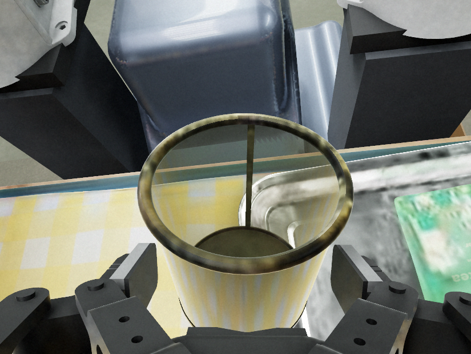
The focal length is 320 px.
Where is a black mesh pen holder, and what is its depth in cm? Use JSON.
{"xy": [270, 222], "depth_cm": 21.8}
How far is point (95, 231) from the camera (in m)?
0.301
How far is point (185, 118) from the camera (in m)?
0.464
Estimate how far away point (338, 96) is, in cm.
51.2
